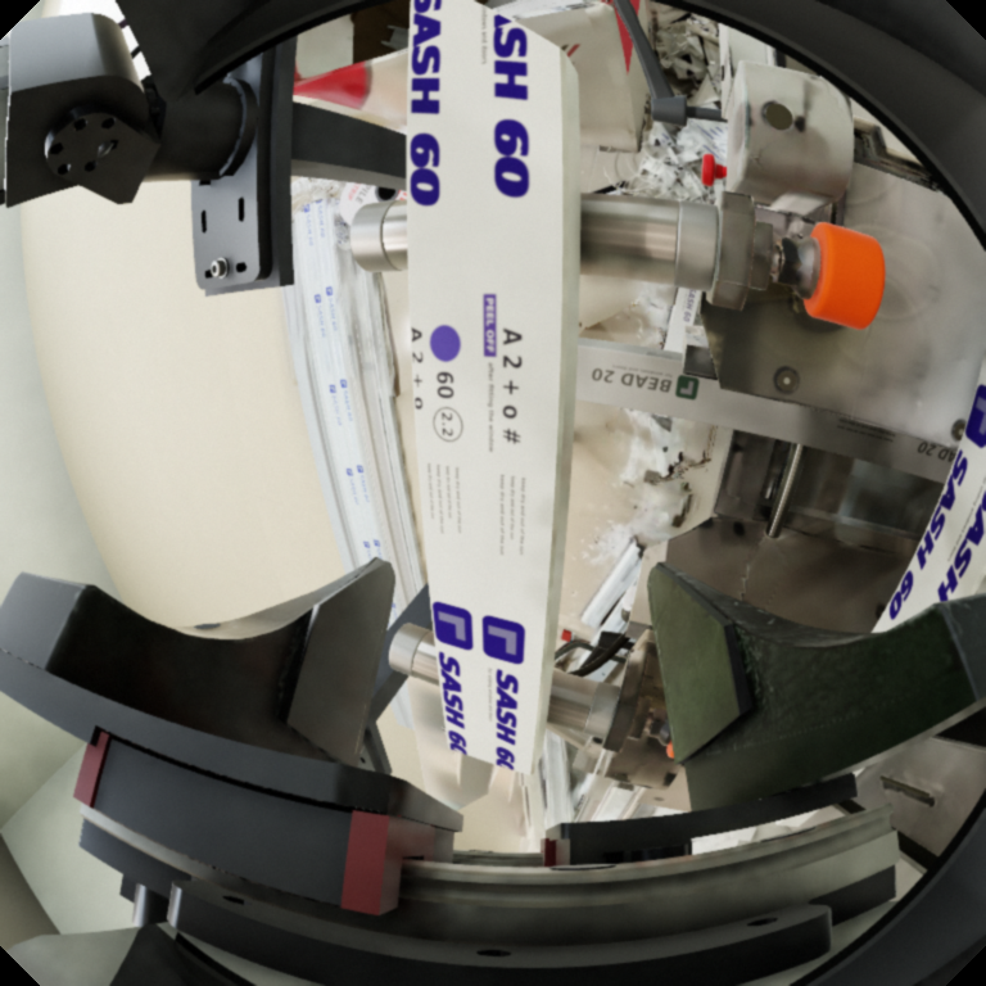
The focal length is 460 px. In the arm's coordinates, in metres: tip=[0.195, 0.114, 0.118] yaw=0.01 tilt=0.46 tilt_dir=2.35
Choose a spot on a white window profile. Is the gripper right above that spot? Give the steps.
White window profile: at (505, 292)
Spot straight below the gripper: (543, 517)
Error right in the picture ≈ -0.014 m
Error up in the picture ≈ 0.078 m
Picture right, in the arm's axes = (cos(yaw), sin(yaw)) = (cos(0.01), sin(0.01)) = (1.000, 0.010)
Picture up, in the arm's axes = (-sin(yaw), cos(yaw)) = (-0.010, 1.000)
Move = error right · picture right + error up · picture up = -0.014 · (1.000, 0.010) + 0.078 · (-0.010, 1.000) = (-0.015, 0.078) m
Target = tip + move = (0.195, 0.114) + (-0.015, 0.078) = (0.180, 0.192) m
Length of the move = √((-0.015)² + 0.078²) = 0.079 m
Lined up (within 0.02 m)? 0.079 ≥ 0.02, so no
